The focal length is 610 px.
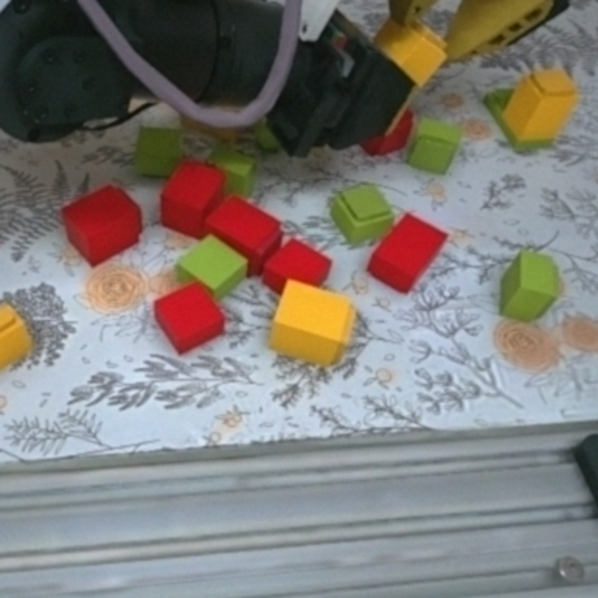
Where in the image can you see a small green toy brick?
(531, 289)

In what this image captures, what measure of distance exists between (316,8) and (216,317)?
0.562 ft

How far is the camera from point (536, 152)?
0.520 metres

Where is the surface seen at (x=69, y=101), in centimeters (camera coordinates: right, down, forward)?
(-9.4, -8.0, 23.4)

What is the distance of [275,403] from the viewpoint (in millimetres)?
350

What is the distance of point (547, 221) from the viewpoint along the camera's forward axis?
473 millimetres

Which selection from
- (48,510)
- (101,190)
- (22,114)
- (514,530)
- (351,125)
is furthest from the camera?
(101,190)

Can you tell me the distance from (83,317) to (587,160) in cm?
41.4

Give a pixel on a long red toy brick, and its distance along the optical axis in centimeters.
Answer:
[398, 266], 39.3 centimeters

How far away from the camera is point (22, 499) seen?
11.95 inches

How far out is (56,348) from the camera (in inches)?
13.63

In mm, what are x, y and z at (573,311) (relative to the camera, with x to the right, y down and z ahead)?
(175, 8, 425)

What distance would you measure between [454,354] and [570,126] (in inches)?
10.76

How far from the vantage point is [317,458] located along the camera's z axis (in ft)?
1.104

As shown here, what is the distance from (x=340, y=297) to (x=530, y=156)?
0.818 feet

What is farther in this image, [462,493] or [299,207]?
[299,207]

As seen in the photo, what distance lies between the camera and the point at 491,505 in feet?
1.110

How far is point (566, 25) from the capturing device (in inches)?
25.60
